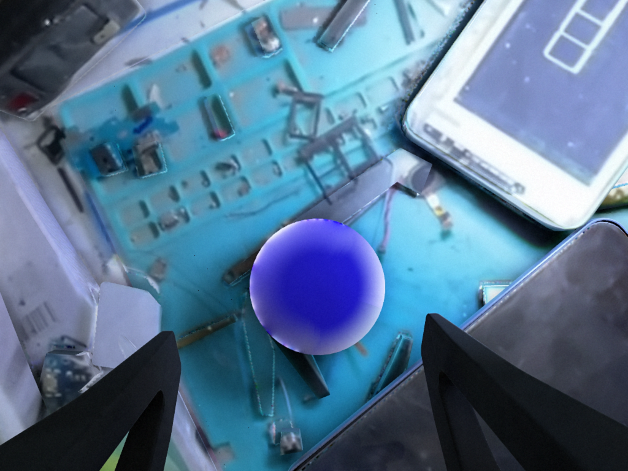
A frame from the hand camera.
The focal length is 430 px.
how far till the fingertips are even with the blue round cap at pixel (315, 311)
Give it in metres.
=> 0.03m ahead.
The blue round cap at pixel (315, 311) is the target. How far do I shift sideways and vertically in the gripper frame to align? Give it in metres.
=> The sideways and vertical offset from the gripper's axis to the blue round cap at pixel (315, 311) is 0.01m to the right and 0.02m down.
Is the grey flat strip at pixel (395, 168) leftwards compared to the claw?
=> nope
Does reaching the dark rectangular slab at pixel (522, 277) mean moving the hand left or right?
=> Right for the dark rectangular slab at pixel (522, 277).
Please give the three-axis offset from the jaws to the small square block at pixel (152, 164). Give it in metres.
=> Estimate: 0.06m to the left, 0.02m up and 0.08m forward.
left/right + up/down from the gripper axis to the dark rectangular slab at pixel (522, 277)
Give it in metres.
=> The in-plane displacement from the gripper axis to the dark rectangular slab at pixel (522, 277) amounts to 0.08m to the right and 0.01m down.
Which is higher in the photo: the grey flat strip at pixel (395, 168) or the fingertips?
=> The grey flat strip at pixel (395, 168) is higher in the photo.
